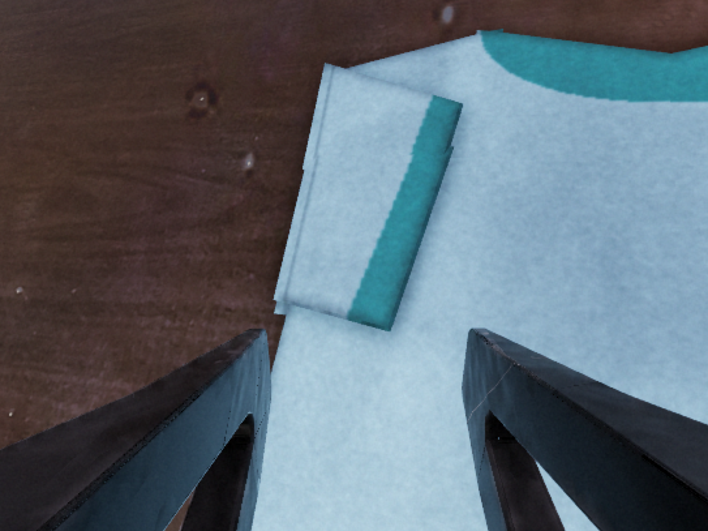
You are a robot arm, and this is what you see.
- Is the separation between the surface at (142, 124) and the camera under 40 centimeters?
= yep
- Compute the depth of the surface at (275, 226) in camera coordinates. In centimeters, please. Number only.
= 22
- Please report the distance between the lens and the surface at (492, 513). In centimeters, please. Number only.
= 7
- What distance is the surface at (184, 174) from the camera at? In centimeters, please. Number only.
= 24
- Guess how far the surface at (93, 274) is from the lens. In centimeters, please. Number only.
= 24
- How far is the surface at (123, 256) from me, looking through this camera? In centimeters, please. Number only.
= 24
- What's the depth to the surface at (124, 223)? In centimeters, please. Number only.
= 25
